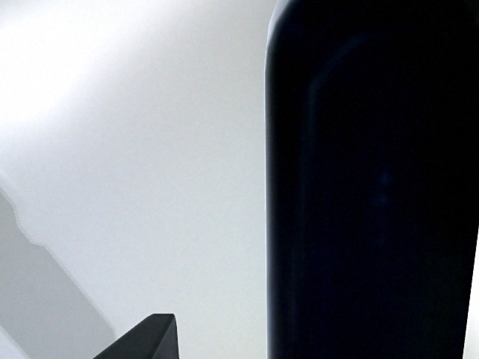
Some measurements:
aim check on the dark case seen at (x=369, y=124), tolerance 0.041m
yes
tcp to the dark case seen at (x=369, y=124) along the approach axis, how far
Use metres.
~0.020m
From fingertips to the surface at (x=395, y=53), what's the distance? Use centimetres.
~3.7cm
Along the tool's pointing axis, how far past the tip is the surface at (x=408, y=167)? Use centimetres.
~2.0cm
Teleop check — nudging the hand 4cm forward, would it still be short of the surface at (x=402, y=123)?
no
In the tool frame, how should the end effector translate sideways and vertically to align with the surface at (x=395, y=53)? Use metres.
right: 0.001m, up: 0.031m
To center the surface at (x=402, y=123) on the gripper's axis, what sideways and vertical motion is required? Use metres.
right: 0.003m, up: 0.022m
